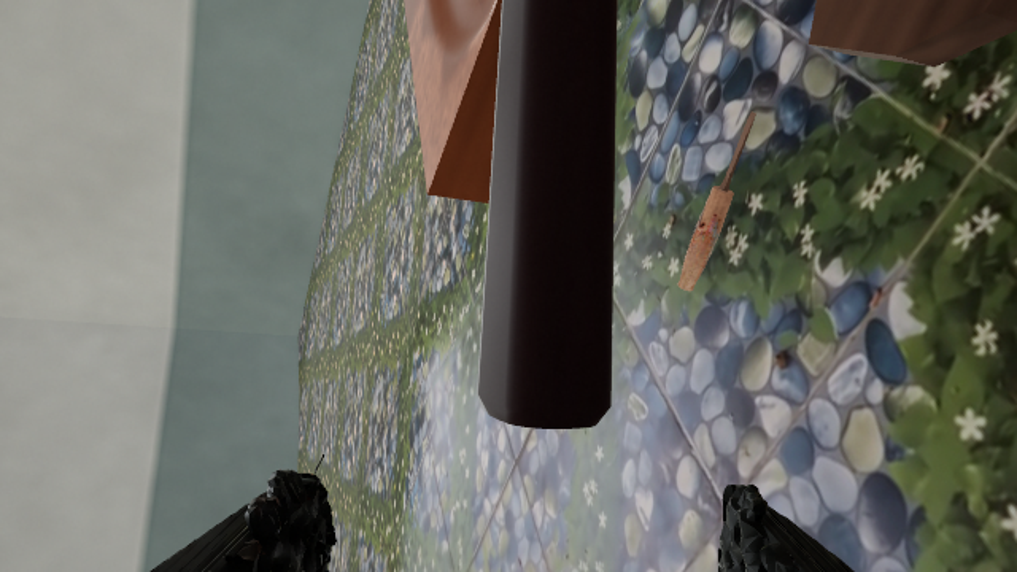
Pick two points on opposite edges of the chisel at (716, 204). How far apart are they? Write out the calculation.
Physical size ≈ 18.8 cm
Opposite edges: (686, 290), (747, 119)
Size in pixels = sqrt((747 - 686)^2 + (290 - 119)^2) = 182 px
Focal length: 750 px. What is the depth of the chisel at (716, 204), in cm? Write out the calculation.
Depth = focal length * physical size / size in pixels = 750 * 18.8 / 182 = 77.5 cm
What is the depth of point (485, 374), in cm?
11.8
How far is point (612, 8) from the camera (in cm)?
11.3
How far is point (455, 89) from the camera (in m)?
0.186
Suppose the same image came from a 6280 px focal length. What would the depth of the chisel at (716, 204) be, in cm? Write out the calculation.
Depth = focal length * physical size / size in pixels = 6280 * 18.8 / 182 = 648.7 cm
